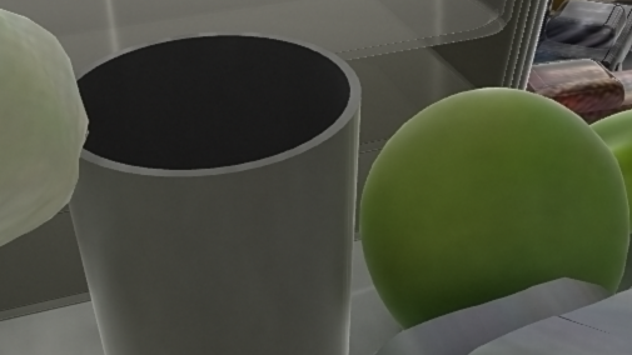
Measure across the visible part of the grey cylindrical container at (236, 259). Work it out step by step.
True span: about 5.1 cm
Edges: (80, 252), (352, 265)
Span in the image = sqrt((352 - 80)^2 + (265 - 252)^2) = 272 px
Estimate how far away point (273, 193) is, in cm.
15.0
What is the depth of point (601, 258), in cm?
18.2
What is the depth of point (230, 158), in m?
0.206
